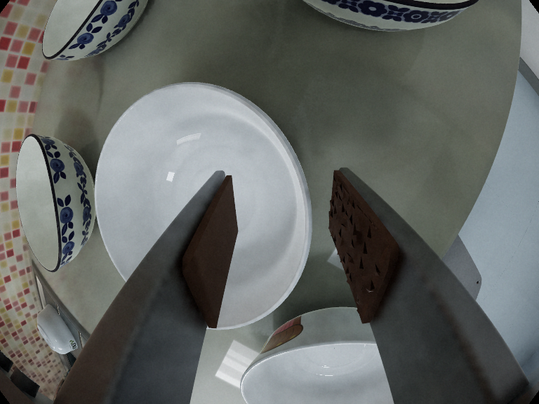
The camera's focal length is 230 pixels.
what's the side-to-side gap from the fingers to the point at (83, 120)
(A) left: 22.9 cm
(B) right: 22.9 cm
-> A
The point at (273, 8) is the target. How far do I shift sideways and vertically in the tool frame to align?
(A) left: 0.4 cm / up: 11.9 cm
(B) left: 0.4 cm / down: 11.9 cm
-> A
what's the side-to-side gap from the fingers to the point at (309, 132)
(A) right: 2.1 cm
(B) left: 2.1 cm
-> A
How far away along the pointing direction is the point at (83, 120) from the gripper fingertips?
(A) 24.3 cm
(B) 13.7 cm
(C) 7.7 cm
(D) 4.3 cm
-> B
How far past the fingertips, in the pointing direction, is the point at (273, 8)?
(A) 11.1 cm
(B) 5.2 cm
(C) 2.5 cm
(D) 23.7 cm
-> A
